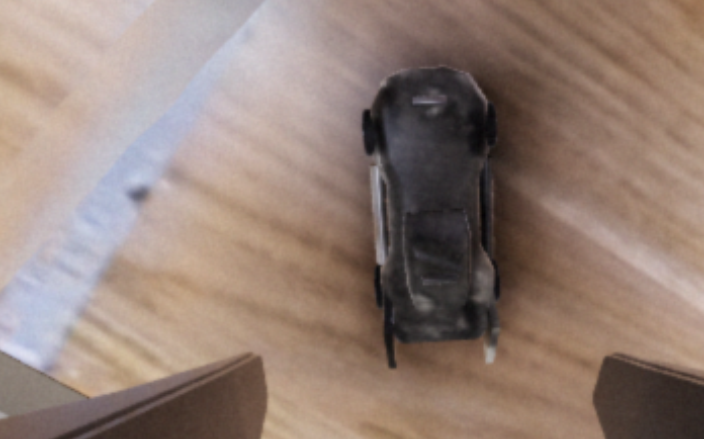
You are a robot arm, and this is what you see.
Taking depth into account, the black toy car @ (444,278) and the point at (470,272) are 0.7 centimeters apart.
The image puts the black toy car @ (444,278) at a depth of 12.9 centimeters.
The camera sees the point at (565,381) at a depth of 15.7 centimeters.
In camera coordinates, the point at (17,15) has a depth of 13.7 centimeters.
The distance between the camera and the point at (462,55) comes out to 13.4 centimeters.
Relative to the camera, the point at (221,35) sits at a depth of 13.6 centimeters.
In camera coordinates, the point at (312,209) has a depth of 14.7 centimeters.
